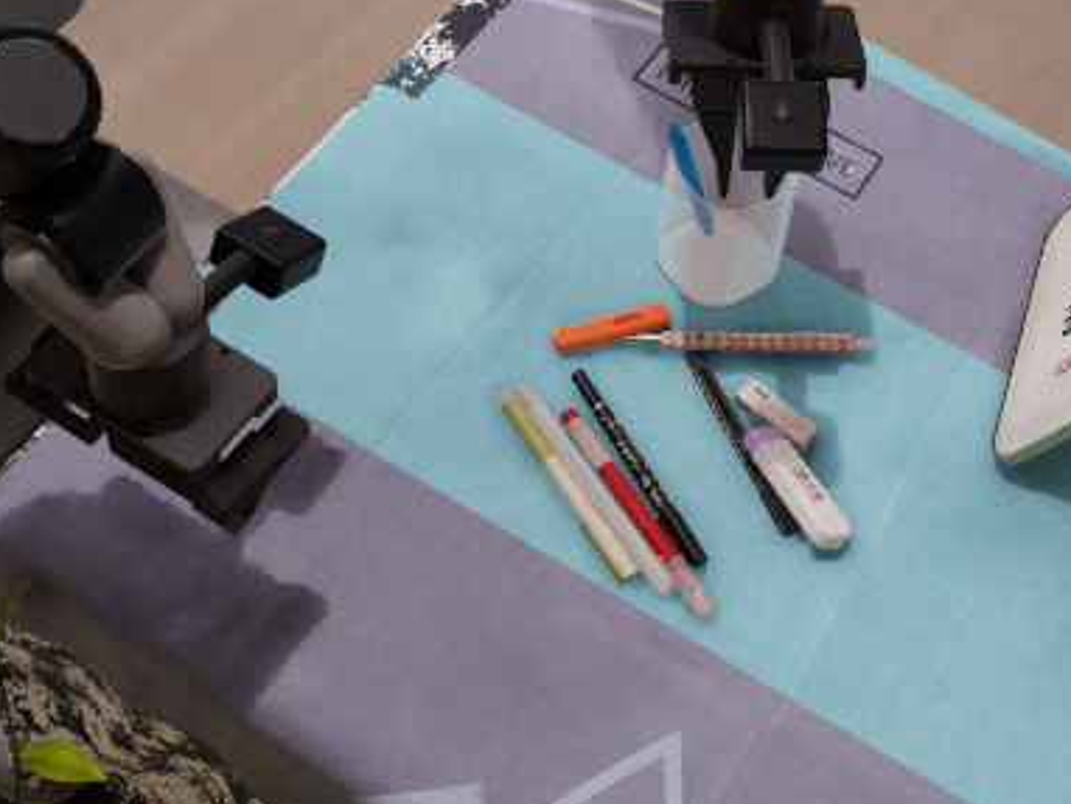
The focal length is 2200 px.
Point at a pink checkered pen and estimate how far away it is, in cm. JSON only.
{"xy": [828, 340], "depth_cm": 130.6}
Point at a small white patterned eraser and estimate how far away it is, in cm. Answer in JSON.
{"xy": [797, 427], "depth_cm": 126.6}
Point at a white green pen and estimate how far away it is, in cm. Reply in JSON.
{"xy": [590, 519], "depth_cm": 121.2}
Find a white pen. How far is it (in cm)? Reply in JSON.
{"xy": [601, 505], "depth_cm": 121.9}
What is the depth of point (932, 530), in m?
1.247
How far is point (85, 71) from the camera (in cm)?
93.3
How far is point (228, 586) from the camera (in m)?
1.172
